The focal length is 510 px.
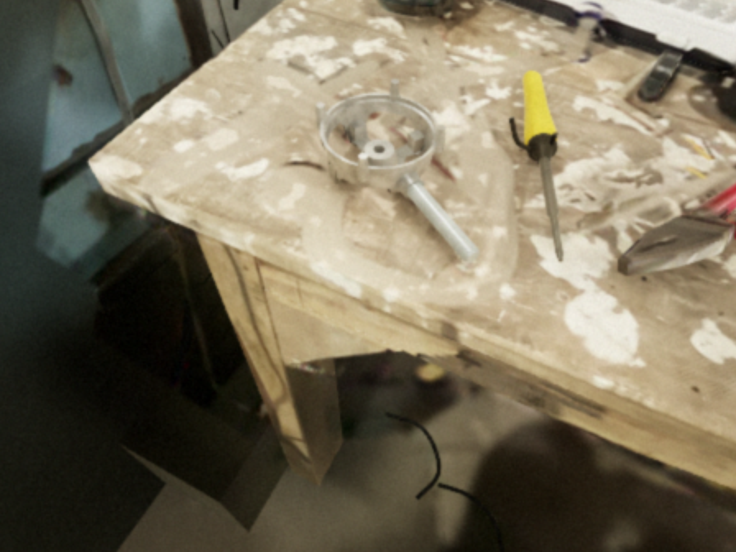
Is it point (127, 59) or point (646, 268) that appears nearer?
point (646, 268)

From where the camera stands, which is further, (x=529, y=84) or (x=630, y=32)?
(x=630, y=32)

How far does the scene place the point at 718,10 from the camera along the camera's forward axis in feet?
1.474

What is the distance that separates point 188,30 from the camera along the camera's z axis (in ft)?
1.842

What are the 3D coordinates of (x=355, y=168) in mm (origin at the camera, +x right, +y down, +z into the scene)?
(-8, -69, 330)

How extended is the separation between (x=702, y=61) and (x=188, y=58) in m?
0.517

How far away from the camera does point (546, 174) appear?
0.342 meters

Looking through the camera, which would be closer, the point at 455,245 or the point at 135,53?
the point at 455,245

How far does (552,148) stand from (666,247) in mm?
109

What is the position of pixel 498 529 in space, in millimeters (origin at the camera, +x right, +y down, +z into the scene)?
(233, 451, 899)

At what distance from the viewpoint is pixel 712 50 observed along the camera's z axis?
1.442 ft

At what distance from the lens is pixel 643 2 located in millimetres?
457

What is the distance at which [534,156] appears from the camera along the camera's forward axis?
37.0cm

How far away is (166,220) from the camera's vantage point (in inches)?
27.11

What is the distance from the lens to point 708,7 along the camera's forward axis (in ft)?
1.485

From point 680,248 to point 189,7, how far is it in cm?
53.1

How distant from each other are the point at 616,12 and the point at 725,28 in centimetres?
9.0
